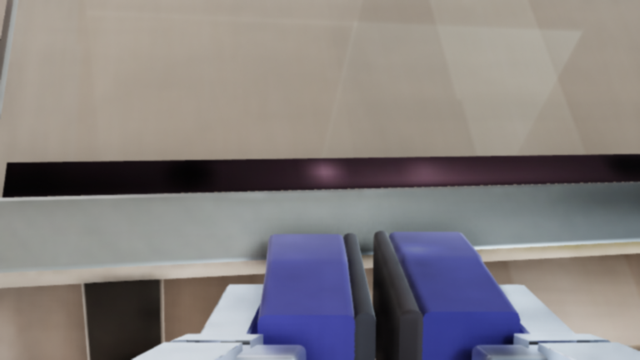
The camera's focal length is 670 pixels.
Compute the depth of the point at 430,250 in camera coordinates. Use inches. No need to be exact. Leave out the unit. 3
How far does the point at 526,163 lie from the point of view of this shot? Use inches. No need to be exact. Leave out the unit. 5
How far from the camera would you say the point at 7,202 is? Use inches. No need to be exact. Leave out the unit. 4
